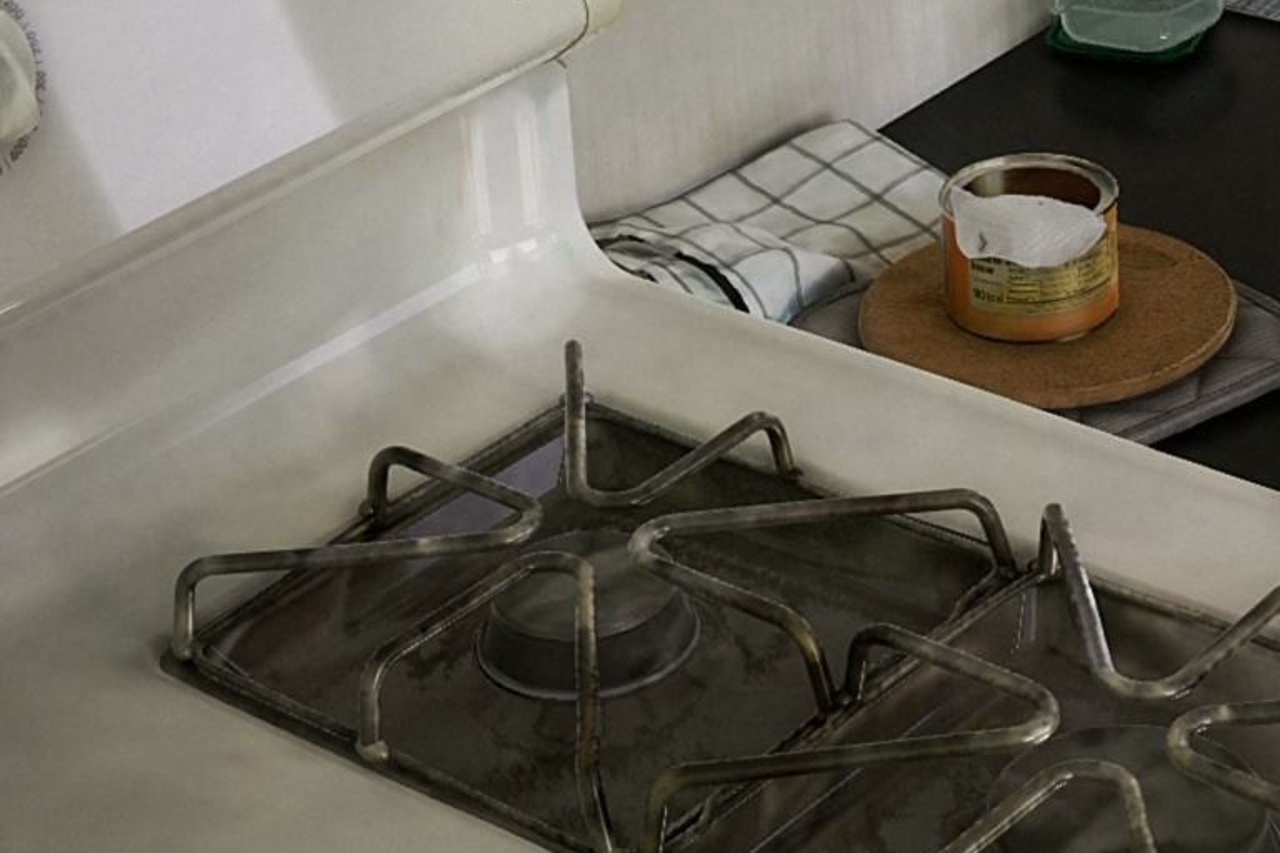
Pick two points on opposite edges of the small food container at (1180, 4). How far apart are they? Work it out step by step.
Real size: about 10.0 cm
Endpoints: (1050, 1), (1222, 1)
Size in the image = 1222 - 1050 = 172 px
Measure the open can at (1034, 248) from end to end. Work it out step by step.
Real size: about 8.3 cm
Endpoints: (943, 250), (1116, 247)
Size in the image = sqrt((1116 - 943)^2 + (250 - 247)^2) = 173 px
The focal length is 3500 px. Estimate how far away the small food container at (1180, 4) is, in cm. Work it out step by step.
Depth = focal length * real size / size in the image = 3500 * 10.0 / 172 = 203.5 cm
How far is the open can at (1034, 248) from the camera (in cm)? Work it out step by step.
Depth = focal length * real size / size in the image = 3500 * 8.3 / 173 = 167.9 cm
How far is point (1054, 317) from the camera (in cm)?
166.9
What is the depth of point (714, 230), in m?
1.747
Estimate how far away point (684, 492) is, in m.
1.327
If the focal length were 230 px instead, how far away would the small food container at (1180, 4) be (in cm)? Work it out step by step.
Depth = focal length * real size / size in the image = 230 * 10.0 / 172 = 13.4 cm
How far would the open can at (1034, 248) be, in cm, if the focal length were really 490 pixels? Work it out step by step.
Depth = focal length * real size / size in the image = 490 * 8.3 / 173 = 23.5 cm
